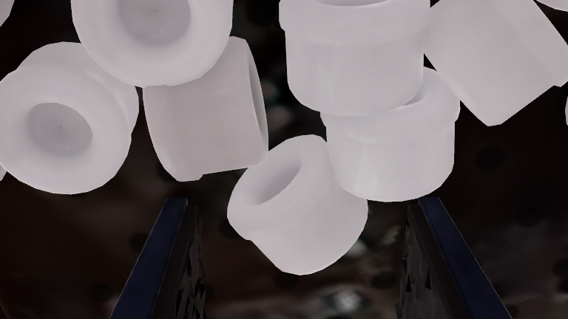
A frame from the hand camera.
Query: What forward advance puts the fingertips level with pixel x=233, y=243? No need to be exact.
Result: 0.02 meters
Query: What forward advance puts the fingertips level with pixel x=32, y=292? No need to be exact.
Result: 0.02 meters
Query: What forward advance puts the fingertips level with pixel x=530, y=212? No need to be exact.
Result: 0.02 meters
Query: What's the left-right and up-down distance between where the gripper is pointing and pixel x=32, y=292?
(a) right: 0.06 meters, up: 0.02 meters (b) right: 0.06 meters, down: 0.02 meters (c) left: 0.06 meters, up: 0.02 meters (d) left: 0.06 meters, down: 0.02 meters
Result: (d)
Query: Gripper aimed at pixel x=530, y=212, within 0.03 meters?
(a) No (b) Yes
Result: (a)
